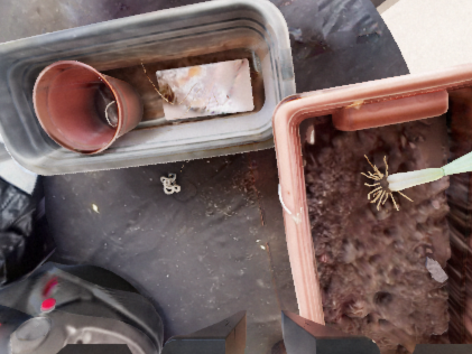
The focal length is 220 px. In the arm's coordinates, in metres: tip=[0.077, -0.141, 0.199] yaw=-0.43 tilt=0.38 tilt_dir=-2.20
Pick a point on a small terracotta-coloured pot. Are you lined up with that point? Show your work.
Small terracotta-coloured pot: pixel (76, 120)
Going straight down, the gripper lands at: (267, 197)
Offset right in the picture ~ -0.252 m
Offset up in the picture ~ 0.127 m
Picture right, in the arm's axes = (cos(yaw), sin(yaw)) = (cos(-0.43), sin(-0.43)) = (0.909, -0.417)
Picture up, in the arm's axes = (-sin(yaw), cos(yaw)) = (0.417, 0.909)
Move = offset right * picture right + offset up * picture up = -0.252 * (0.909, -0.417) + 0.127 * (0.417, 0.909) = (-0.176, 0.221) m
Target = tip + move = (0.077, -0.141) + (-0.176, 0.221) = (-0.099, 0.080) m
Length of the move = sqrt((-0.176)**2 + 0.221**2) = 0.283 m
Lined up (within 0.02 m)? 0.283 >= 0.02, so no
